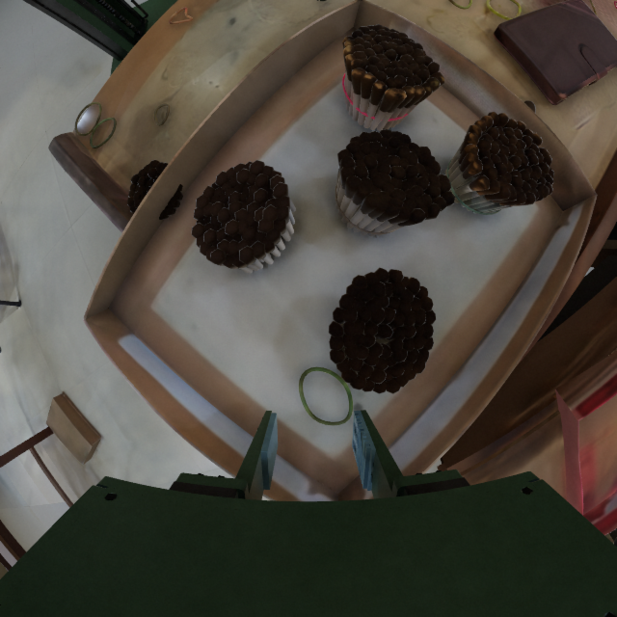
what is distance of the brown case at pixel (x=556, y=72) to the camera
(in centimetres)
It's about 16.0 cm away.
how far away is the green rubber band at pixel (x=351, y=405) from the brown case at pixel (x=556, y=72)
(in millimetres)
Just about 341 mm.
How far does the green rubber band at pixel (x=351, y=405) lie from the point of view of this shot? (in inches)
The green rubber band at pixel (x=351, y=405) sits about 8.4 in away.
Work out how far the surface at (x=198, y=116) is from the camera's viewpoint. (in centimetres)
Around 23.2 cm.
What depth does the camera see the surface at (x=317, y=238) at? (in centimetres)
20.9 cm, roughly.
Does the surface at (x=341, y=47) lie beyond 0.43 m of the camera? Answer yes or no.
no
